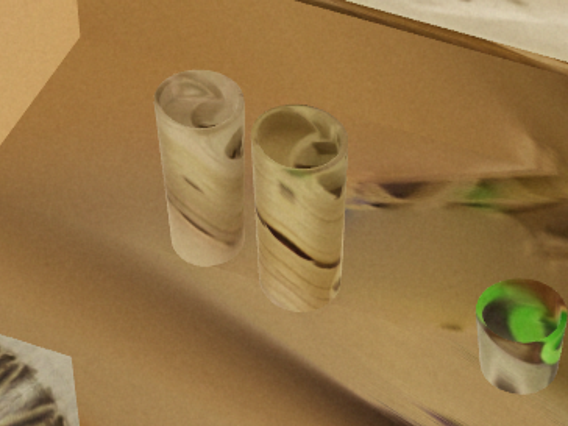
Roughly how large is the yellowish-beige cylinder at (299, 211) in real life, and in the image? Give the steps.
Actual size ≈ 22.0 cm
Edges: (299, 104), (299, 311)
Size in pixels = 311 - 104 = 207 px
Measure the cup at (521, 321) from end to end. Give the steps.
Actual size ≈ 11.8 cm
Edges: (521, 277), (521, 394)
Size in pixels = 394 - 277 = 117 px
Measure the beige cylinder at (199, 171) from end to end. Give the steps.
Actual size ≈ 21.0 cm
Edges: (199, 70), (199, 264)
Size in pixels = 264 - 70 = 194 px
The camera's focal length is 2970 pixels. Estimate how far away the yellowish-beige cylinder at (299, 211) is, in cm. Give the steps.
Distance = focal length × actual size / size in pixels = 2970 × 22.0 / 207 = 315.7 cm
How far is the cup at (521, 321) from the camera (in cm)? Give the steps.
Distance = focal length × actual size / size in pixels = 2970 × 11.8 / 117 = 299.5 cm
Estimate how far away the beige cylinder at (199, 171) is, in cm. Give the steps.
Distance = focal length × actual size / size in pixels = 2970 × 21.0 / 194 = 321.5 cm
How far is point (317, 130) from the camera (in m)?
3.010
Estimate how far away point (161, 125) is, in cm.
302.6
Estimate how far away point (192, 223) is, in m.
3.090
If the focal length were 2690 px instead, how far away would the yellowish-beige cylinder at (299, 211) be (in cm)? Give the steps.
Distance = focal length × actual size / size in pixels = 2690 × 22.0 / 207 = 285.9 cm
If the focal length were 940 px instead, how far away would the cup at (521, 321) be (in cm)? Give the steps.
Distance = focal length × actual size / size in pixels = 940 × 11.8 / 117 = 94.8 cm
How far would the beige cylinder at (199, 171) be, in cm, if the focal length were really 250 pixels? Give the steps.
Distance = focal length × actual size / size in pixels = 250 × 21.0 / 194 = 27.1 cm
